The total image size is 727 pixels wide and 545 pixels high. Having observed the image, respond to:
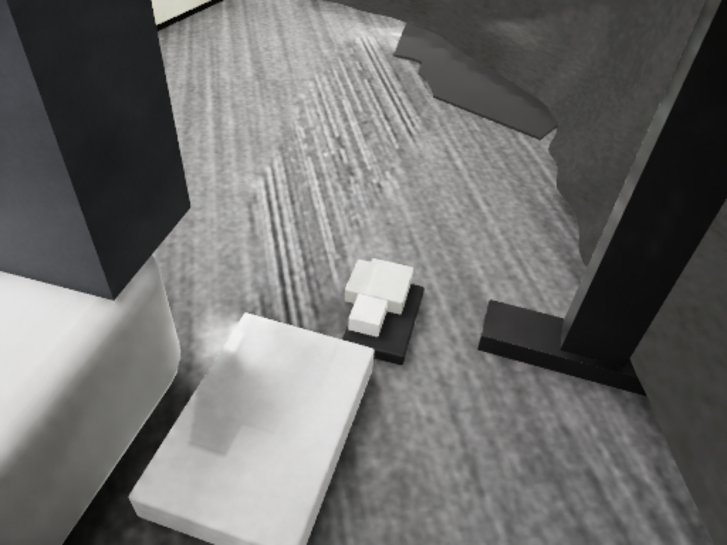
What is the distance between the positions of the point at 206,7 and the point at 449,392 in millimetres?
1337

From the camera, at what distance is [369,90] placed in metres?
1.29

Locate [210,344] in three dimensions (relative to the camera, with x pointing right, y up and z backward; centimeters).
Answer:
(-20.0, -9.4, -75.8)

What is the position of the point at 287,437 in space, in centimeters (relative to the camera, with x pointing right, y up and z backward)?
(-8.1, -17.6, -61.7)

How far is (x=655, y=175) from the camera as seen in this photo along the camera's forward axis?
21.72 inches

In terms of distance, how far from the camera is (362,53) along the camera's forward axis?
1.43 m

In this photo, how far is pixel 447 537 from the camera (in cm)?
59.6

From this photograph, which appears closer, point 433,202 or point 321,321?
point 321,321

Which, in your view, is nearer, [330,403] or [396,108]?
[330,403]

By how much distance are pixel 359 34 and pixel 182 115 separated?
1.900 ft

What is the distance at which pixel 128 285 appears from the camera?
1.714ft

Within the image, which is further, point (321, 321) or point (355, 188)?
point (355, 188)

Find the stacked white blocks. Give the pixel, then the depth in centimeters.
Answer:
[381, 303], 76.6 centimeters

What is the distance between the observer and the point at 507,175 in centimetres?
107.9

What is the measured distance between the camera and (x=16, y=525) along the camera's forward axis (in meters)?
0.44

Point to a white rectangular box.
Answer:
(290, 402)

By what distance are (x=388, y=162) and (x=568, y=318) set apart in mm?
488

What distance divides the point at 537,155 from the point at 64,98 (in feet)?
3.04

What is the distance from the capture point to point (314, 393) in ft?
2.16
